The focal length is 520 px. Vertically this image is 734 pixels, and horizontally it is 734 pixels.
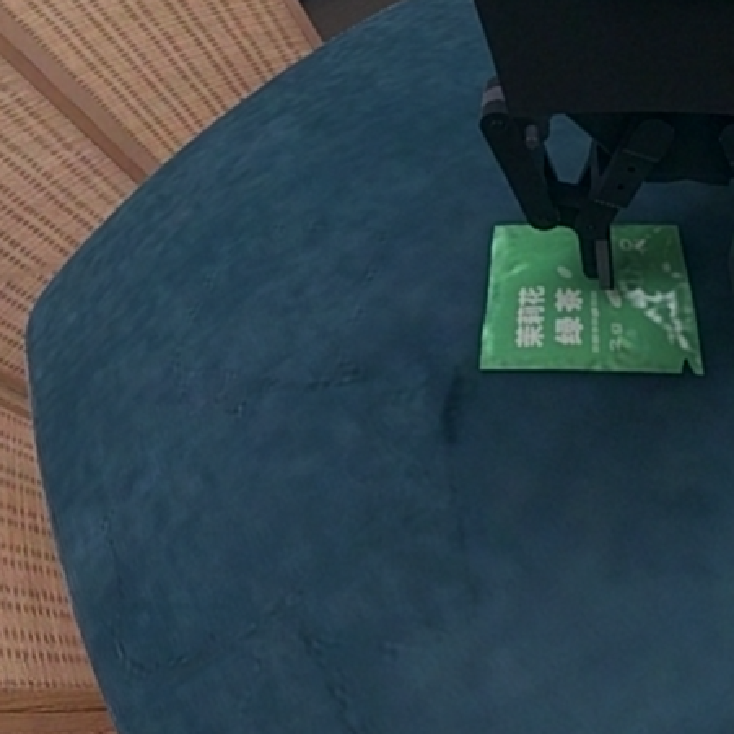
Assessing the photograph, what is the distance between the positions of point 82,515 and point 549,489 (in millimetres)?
297

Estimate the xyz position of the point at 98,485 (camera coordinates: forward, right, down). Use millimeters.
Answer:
(313, -184, 72)

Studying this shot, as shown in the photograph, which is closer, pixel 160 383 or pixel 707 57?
pixel 707 57

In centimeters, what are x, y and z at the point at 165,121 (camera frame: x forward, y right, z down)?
(93.3, -41.4, -51.1)

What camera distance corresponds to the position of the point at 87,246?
0.49m

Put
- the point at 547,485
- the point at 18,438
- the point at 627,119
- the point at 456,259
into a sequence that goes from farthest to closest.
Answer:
1. the point at 18,438
2. the point at 456,259
3. the point at 547,485
4. the point at 627,119

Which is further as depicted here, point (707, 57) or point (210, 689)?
point (210, 689)

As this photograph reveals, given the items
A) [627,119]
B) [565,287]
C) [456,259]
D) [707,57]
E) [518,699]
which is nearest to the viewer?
[707,57]

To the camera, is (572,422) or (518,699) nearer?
(518,699)

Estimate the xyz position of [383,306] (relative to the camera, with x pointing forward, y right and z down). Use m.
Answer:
(0.278, 0.008, -0.032)

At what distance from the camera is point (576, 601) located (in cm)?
17.1

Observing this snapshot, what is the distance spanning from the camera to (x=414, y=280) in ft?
0.91

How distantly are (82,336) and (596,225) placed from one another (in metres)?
0.41

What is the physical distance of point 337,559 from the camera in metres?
0.22

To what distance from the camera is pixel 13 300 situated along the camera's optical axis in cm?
73.1

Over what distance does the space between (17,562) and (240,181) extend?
21.75 inches

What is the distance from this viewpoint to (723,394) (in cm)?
18.3

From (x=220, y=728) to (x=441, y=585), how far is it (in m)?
0.14

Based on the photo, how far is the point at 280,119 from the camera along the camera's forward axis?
0.44m

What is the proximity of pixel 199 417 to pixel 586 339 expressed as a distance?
8.53 inches

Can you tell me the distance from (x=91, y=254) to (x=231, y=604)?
0.40 m

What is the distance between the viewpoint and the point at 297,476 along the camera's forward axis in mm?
249

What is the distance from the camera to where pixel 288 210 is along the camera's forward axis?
0.36m
